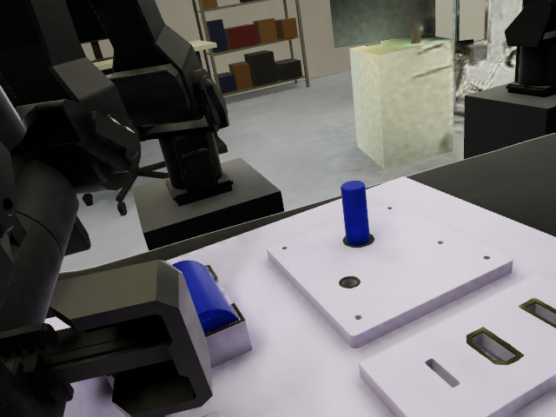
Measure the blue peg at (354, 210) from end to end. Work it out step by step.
Physical size ≈ 4.4 cm
Opposite edges: (352, 180), (358, 245)
Size in pixels = √((358 - 352)² + (245 - 180)²) = 65 px
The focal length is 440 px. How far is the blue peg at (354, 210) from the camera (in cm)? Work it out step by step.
Distance = focal length · physical size / size in pixels = 440 · 4.4 / 65 = 29.8 cm
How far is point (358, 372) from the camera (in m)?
0.208
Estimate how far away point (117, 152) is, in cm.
26.6
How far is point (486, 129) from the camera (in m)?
0.647
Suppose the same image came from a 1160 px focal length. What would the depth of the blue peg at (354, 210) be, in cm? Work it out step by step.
Distance = focal length · physical size / size in pixels = 1160 · 4.4 / 65 = 78.5 cm
